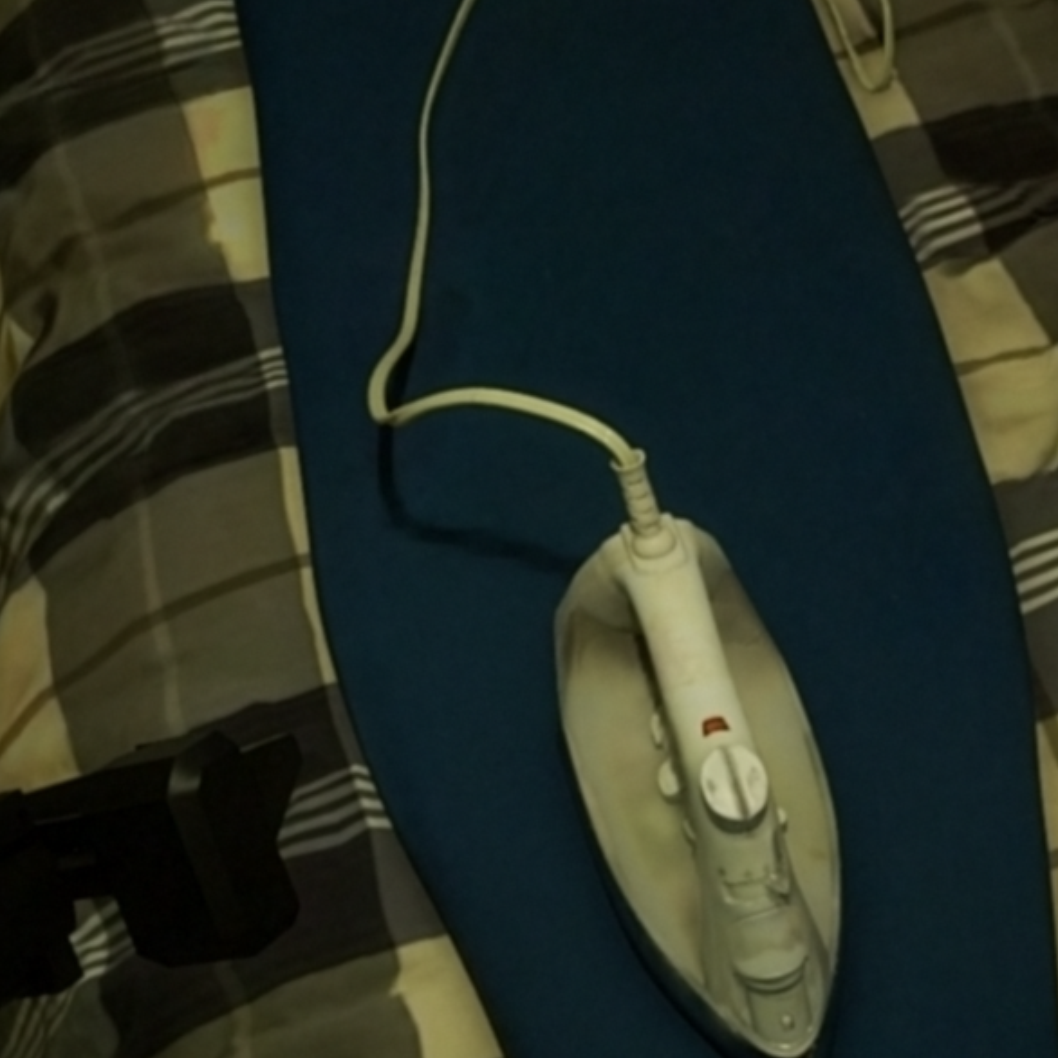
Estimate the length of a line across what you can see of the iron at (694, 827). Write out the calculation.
Physical size ≈ 11.1 cm
Endpoints: (594, 861), (826, 784)
Apparent size = √((826 − 594)² + (861 − 784)²) = 244 px
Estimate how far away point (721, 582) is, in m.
0.959
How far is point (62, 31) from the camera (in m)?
1.353
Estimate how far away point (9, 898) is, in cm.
59.2
